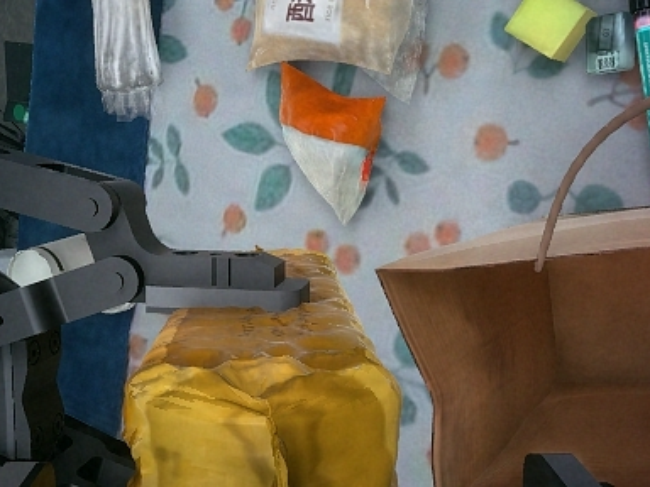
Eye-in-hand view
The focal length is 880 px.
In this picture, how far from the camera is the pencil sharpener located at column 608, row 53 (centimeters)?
53.5 centimeters
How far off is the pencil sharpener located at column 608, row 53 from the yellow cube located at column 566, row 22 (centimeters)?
3.4 centimeters
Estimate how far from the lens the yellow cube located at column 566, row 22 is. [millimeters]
524 millimeters
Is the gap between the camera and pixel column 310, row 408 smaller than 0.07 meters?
No
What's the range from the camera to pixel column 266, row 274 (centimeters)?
21.1 centimeters
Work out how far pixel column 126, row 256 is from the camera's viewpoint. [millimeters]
214 millimeters
